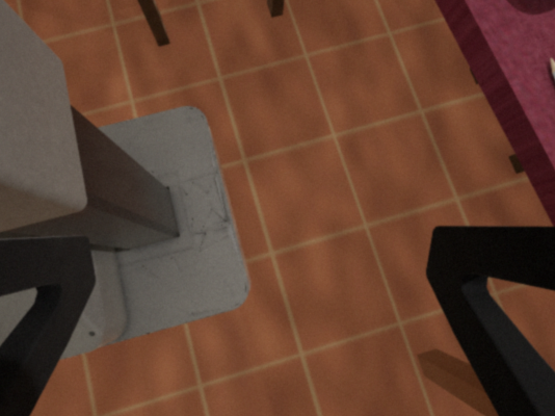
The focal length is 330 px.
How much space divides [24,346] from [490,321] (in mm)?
94

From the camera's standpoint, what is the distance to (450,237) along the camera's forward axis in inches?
3.14

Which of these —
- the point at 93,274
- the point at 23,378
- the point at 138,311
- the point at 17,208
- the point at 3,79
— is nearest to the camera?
the point at 23,378

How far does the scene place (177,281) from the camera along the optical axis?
73.5cm

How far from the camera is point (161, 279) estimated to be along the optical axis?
73.4 cm

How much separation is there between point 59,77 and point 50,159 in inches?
4.22

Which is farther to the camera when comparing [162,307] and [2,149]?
[162,307]

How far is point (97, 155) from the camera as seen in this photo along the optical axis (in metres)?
0.40

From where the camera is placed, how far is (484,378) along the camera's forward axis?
6.9 cm

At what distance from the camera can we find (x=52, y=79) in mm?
297

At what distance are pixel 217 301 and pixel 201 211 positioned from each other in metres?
0.20

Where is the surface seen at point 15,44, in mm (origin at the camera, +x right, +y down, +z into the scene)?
(-206, -128, 250)

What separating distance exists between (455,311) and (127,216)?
0.47 m

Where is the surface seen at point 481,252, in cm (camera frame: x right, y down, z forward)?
(4.1, 0.9, 6.9)

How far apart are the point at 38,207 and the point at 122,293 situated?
517mm

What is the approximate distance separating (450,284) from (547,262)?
0.03m

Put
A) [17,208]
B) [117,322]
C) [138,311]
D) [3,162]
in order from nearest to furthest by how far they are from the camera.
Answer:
1. [3,162]
2. [17,208]
3. [117,322]
4. [138,311]

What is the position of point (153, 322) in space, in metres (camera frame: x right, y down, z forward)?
(-0.272, 0.251, 0.718)

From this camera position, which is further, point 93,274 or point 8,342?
point 93,274

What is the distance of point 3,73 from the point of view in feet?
0.74

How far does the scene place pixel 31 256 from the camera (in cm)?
6.3

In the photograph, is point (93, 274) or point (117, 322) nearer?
point (93, 274)

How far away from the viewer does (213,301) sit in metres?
0.73
